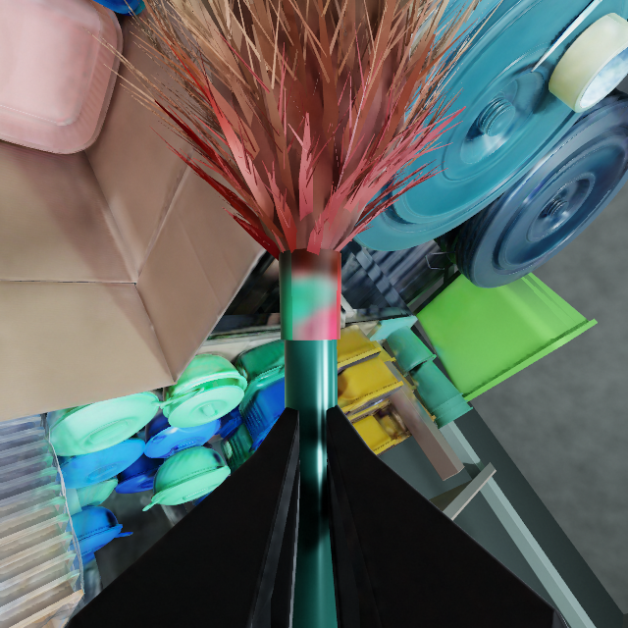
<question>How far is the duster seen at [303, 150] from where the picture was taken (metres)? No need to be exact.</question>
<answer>0.09 metres</answer>
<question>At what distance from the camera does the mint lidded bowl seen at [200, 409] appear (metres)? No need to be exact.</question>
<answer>0.89 metres</answer>
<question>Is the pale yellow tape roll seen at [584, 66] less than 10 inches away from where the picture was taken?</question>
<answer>no</answer>
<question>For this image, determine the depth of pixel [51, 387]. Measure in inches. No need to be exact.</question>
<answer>21 inches</answer>
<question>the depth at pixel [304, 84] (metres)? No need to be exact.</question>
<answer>0.09 metres</answer>
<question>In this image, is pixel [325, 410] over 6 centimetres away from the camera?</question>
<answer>yes</answer>
